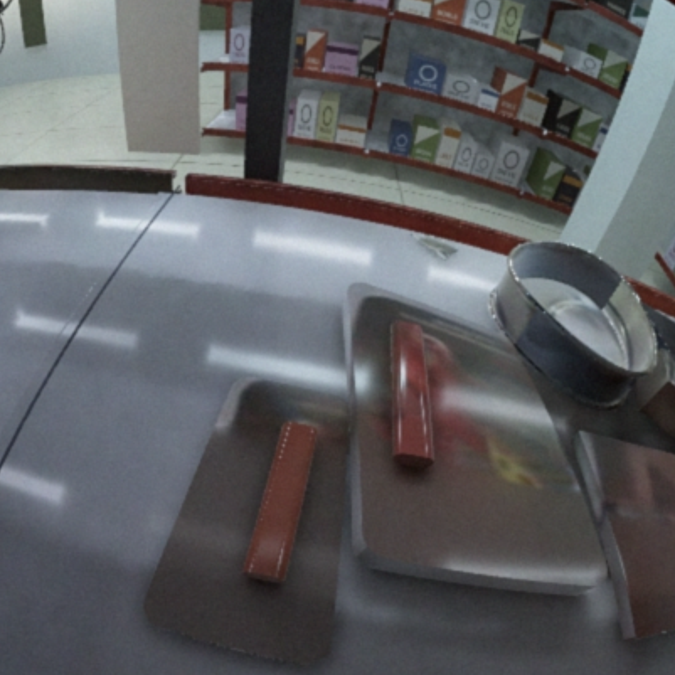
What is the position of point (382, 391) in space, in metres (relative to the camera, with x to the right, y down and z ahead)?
(0.028, 0.033, 0.267)

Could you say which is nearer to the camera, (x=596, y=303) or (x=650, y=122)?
(x=596, y=303)

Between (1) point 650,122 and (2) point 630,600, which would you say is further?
(1) point 650,122

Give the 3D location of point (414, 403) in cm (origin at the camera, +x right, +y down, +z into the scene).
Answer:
(4.5, 3.7, 24.9)

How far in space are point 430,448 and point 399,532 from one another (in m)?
0.049

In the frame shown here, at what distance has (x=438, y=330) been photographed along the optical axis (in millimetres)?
316

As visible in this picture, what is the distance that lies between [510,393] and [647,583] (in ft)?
0.557

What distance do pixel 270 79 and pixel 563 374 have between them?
0.397 meters

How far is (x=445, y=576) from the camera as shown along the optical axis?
204 millimetres

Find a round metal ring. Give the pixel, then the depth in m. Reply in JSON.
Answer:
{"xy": [584, 350], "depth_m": 0.299}

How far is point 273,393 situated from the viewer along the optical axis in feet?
0.895

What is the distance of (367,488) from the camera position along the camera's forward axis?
0.718 feet

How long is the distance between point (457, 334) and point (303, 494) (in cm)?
16.8

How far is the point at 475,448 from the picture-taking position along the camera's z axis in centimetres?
25.0

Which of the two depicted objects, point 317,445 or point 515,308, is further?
point 515,308

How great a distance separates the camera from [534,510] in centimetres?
22.6

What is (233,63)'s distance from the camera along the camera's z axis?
187.5 centimetres

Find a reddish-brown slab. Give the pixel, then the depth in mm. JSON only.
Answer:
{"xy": [643, 504], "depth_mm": 254}

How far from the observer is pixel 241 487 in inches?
8.82
